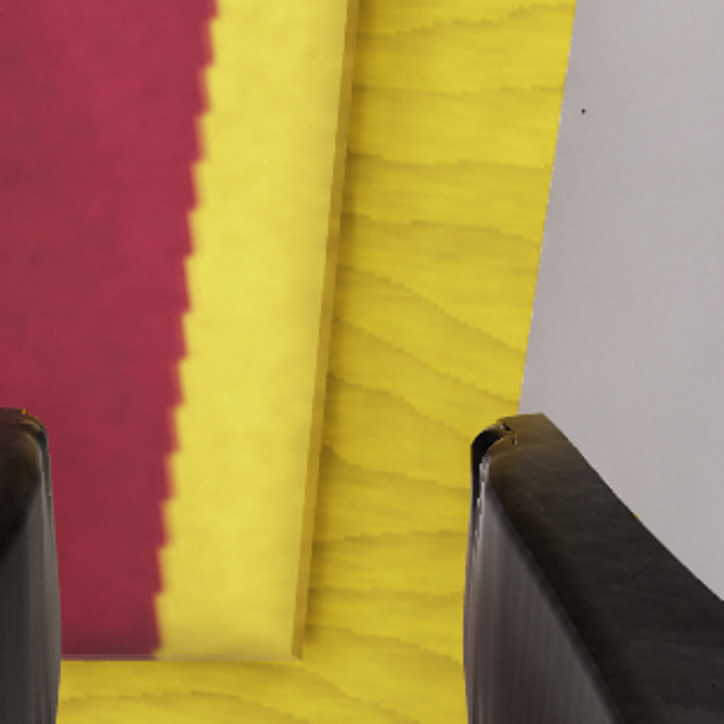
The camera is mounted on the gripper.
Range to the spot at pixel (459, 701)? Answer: approx. 180 mm
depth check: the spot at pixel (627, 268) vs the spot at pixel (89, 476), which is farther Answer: the spot at pixel (627, 268)
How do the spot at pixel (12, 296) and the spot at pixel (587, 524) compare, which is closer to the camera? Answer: the spot at pixel (587, 524)
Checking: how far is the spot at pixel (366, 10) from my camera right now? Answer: approx. 173 mm
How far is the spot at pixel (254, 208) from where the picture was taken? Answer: approx. 170 mm
